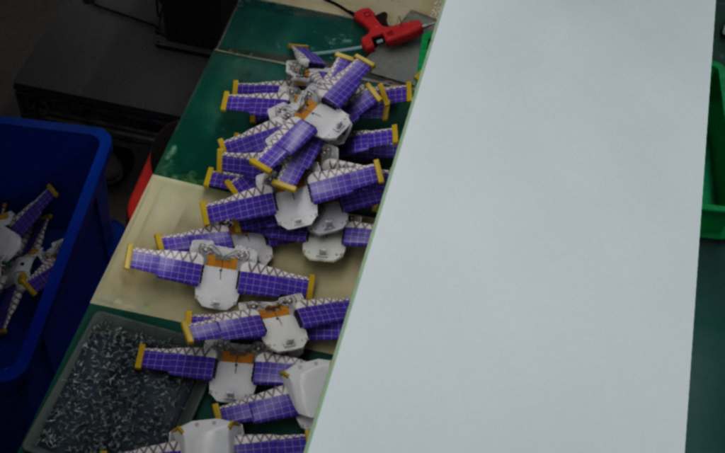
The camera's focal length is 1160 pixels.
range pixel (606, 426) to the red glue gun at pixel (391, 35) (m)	1.09
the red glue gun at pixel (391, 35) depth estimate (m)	2.19
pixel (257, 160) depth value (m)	1.79
